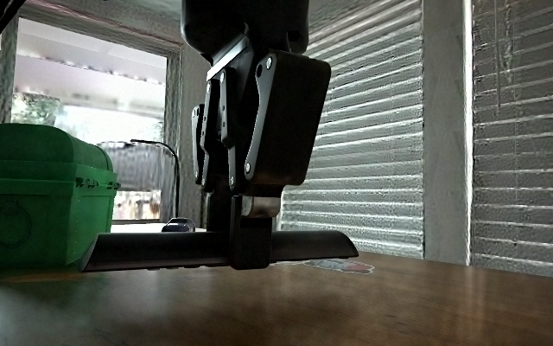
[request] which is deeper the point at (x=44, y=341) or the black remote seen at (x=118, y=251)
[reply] black remote seen at (x=118, y=251)
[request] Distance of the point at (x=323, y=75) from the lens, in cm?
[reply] 15.4
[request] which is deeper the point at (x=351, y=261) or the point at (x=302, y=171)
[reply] point at (x=351, y=261)
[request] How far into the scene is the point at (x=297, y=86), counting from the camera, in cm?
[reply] 15.0
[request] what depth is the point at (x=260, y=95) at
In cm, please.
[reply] 15.6
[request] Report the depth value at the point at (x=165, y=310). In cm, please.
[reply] 16.1
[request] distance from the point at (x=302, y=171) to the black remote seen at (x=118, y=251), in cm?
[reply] 9.2
